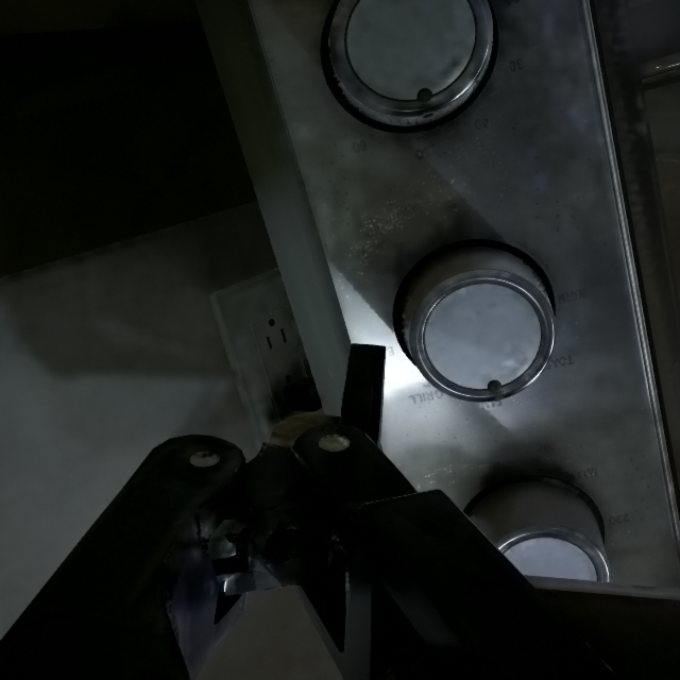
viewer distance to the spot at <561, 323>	8 in
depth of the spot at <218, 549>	5 in
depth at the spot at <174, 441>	5 in
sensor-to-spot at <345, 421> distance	5 in
